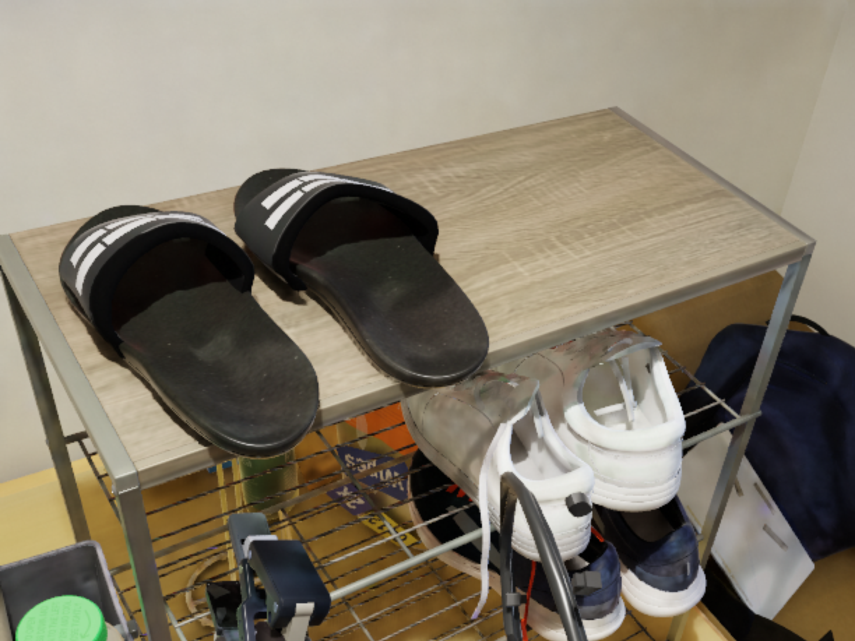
Query: The black slide at <323, 215>: how wide?
(A) 295 mm
(B) 210 mm
(C) 150 mm
(D) 107 mm
Result: (D)
Query: Guess how far the shoe rack at <636, 201> is from the lens.
(A) 505 mm
(B) 3213 mm
(C) 1734 mm
(D) 936 mm
Result: (D)
